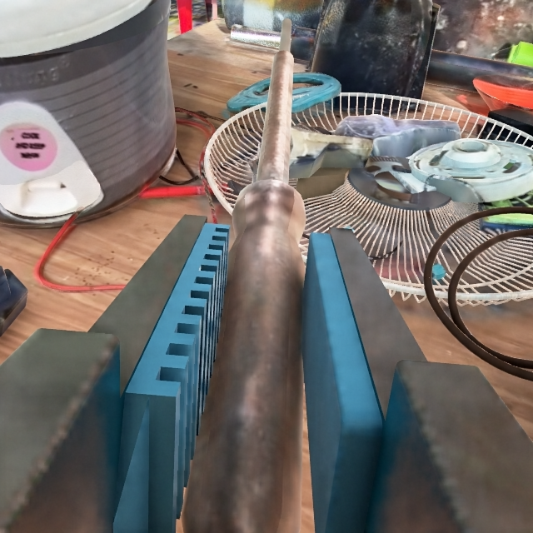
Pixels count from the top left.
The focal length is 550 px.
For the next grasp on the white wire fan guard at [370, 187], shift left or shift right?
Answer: right
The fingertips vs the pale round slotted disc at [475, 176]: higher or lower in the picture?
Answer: lower
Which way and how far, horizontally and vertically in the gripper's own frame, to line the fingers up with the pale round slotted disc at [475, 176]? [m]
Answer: 0.166 meters to the right, 0.058 meters down
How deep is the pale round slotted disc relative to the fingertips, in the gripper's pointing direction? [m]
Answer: roughly 0.377 meters
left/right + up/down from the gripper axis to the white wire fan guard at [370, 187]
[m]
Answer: 0.078 meters to the right, 0.067 meters down
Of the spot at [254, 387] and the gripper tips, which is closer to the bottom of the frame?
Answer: the spot at [254, 387]
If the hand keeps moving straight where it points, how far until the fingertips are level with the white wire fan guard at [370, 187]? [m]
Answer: roughly 0.372 meters
